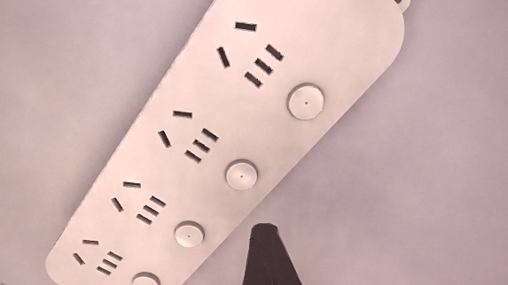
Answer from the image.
Input: Along the approach direction, how far must the gripper still advance to reach the white power strip @ (246, 105)? No need to be exact. Write numbers in words.
Output: five centimetres
Input: Is point (470, 119) leftward or rightward of the gripper?
Output: right
Input: What distance along the pointing axis separates the jaws from point (470, 119)? No need to be exact. Write numbers in words.
Output: seven centimetres
Input: Within 1 centimetre, is the end effector aimed at the white power strip @ (246, 105)?
Output: no
Input: With respect to the gripper, is point (67, 269) located on the left or on the right?
Output: left
